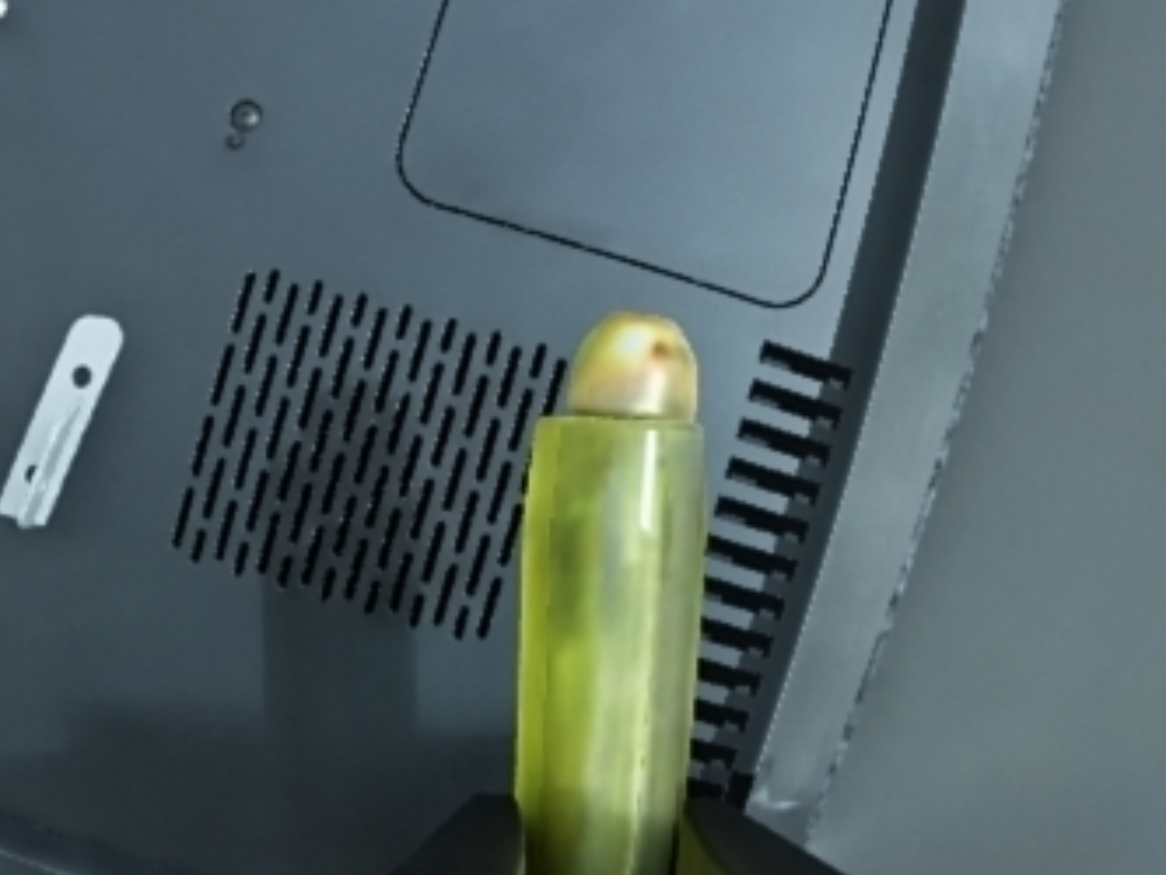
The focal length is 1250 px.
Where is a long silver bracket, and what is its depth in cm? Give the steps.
Location: (47, 432)
Endpoints: (17, 522), (103, 318)
Apparent size = sqrt((103 - 17)^2 + (522 - 318)^2) = 221 px
True size: about 2.6 cm
Depth = focal length * true size / apparent size = 1250 * 2.6 / 221 = 14.7 cm
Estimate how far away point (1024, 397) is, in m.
0.18
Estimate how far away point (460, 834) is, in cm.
9.5
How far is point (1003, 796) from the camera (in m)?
0.19
